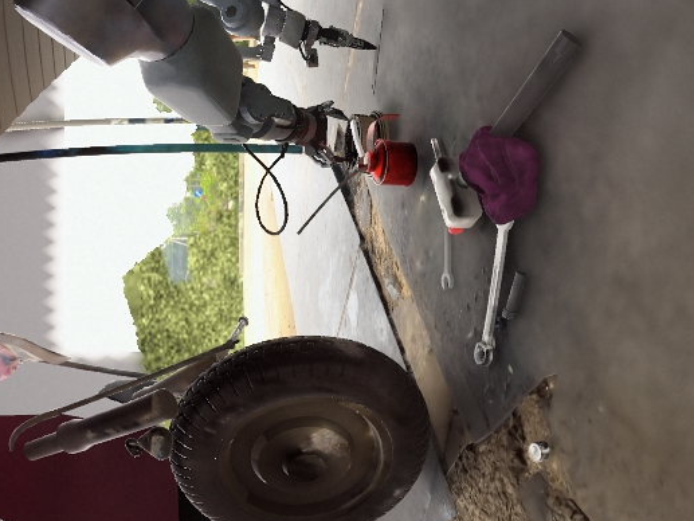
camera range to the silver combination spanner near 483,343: 20 in
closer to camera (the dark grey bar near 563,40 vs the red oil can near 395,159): The dark grey bar
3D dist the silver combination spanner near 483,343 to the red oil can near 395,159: 14 in
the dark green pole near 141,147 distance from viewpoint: 62 in
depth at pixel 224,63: 17 in
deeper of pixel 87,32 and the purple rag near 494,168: The purple rag near 494,168
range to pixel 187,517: 27 in
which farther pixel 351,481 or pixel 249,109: Pixel 351,481
